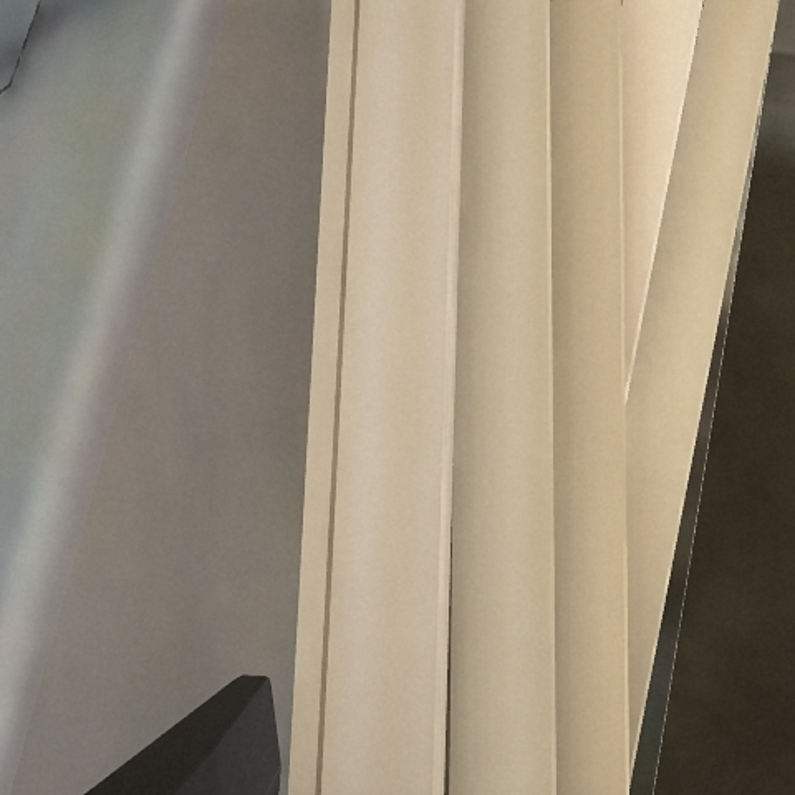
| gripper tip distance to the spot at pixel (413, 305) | 83 millimetres. |
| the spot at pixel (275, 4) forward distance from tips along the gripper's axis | 230 millimetres. |
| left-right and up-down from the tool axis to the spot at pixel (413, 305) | 23 millimetres to the left, 12 millimetres up. |
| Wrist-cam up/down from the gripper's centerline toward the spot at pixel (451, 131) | Up. |
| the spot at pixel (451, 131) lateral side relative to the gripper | Left. |
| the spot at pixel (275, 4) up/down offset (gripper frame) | 35 millimetres up. |
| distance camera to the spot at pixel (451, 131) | 182 millimetres. |
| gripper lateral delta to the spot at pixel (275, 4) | 80 millimetres to the left. |
